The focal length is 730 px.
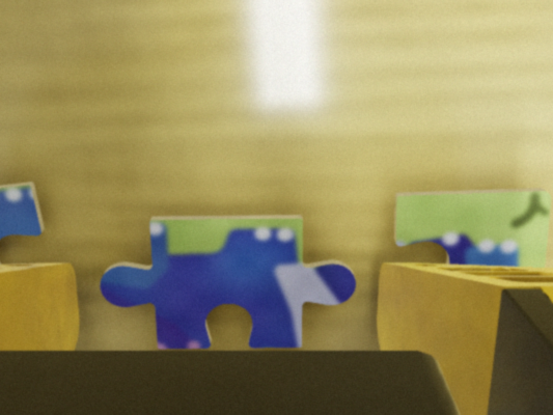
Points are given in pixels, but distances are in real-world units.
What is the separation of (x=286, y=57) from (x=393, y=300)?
4.7 centimetres

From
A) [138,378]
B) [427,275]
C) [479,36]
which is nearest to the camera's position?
[138,378]

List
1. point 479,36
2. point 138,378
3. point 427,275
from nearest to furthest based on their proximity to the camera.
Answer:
point 138,378 → point 427,275 → point 479,36

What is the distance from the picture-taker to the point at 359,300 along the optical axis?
0.488 feet

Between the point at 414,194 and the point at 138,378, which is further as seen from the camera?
the point at 414,194

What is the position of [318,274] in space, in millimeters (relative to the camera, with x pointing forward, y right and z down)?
(144, 8, 13)

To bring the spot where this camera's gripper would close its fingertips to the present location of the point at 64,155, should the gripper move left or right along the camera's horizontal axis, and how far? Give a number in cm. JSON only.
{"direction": "left", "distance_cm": 3.1}

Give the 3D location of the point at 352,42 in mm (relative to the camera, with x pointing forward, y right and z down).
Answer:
(132, 14, -30)

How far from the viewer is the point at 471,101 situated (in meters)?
0.136

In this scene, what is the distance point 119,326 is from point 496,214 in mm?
78

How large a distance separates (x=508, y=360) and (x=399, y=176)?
7.2 centimetres

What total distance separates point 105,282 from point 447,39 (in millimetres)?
79

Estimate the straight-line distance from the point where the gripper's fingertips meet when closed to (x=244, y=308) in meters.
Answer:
0.014

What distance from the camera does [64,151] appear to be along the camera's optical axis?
138 millimetres

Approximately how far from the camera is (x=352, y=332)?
0.151 meters

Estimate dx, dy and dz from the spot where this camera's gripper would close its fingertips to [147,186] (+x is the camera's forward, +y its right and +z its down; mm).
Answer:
(4, -16, -21)

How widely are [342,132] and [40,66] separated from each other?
0.185ft

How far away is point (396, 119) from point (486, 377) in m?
0.068

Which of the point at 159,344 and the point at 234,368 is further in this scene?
the point at 159,344

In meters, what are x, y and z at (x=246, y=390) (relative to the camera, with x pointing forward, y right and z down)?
(0.047, -0.002, 0.012)

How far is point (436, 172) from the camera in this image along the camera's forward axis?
0.140m

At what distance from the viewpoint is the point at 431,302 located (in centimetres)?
10.0

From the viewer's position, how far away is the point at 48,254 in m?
0.144

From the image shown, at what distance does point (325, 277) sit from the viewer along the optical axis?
5.67 inches

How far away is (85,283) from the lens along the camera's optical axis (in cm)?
14.6
